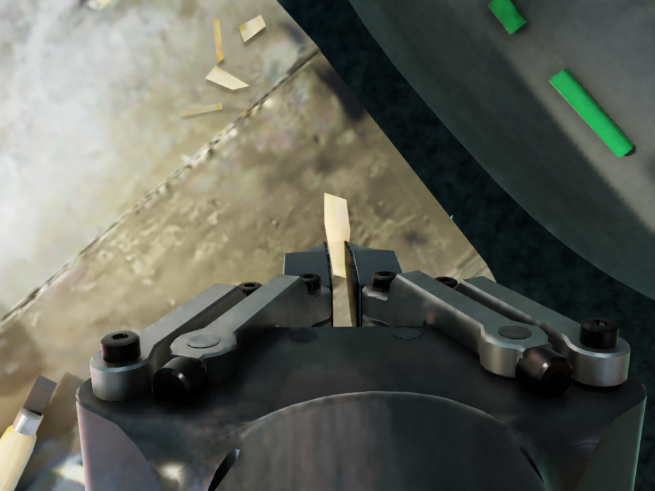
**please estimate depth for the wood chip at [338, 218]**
Somewhere near 23.2 cm.

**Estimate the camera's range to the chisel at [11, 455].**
Somewhere near 27.1 cm.

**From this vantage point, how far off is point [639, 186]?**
31.4 cm or so.

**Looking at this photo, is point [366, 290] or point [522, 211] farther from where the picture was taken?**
Point [522, 211] is the farther one.

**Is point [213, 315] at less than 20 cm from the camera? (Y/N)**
Y.

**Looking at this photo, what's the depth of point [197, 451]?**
Close to 10.9 cm.

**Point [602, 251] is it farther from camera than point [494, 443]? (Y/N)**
Y.

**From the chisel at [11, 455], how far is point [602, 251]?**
I'd say 28.4 cm.

